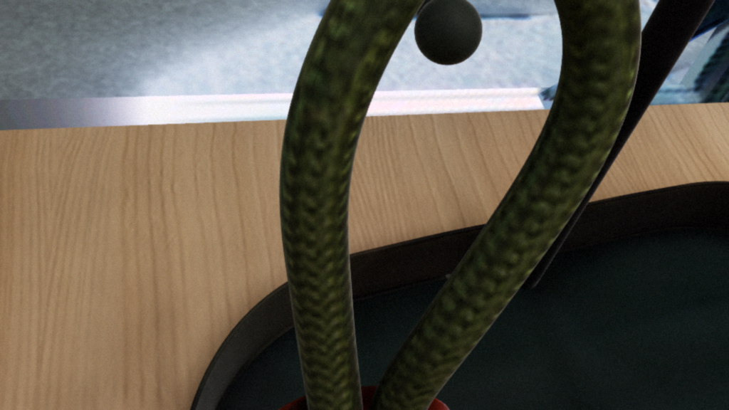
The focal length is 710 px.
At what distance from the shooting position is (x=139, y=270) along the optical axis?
268 mm

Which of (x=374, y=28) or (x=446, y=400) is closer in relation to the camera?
(x=374, y=28)

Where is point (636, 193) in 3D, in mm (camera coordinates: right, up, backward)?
(110, 4, -287)

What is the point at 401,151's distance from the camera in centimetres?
32.7

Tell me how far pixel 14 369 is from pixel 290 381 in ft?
0.303

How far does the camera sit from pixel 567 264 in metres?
0.297

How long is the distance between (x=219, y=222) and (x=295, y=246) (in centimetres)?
22.2

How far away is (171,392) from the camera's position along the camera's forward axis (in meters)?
0.241

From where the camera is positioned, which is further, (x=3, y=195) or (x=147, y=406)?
(x=3, y=195)

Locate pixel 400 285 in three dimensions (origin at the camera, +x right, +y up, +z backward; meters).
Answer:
(0.014, -0.031, -0.276)

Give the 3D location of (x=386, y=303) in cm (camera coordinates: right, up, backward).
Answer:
(0.8, -3.8, -27.2)

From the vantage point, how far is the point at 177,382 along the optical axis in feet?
0.798

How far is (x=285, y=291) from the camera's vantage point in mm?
238

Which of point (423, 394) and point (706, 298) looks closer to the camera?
point (423, 394)

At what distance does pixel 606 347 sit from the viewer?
0.274 meters

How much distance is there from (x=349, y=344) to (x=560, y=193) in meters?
0.030

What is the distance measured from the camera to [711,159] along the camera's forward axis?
1.167 ft

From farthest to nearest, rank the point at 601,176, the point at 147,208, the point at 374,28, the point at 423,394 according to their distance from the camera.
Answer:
the point at 147,208 > the point at 601,176 > the point at 423,394 > the point at 374,28

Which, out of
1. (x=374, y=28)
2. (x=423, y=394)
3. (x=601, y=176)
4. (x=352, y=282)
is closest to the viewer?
(x=374, y=28)

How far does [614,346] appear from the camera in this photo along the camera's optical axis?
27.5 cm

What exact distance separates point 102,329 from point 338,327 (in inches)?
7.69

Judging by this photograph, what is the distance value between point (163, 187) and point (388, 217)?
0.095 metres

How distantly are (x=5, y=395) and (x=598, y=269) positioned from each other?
228 millimetres
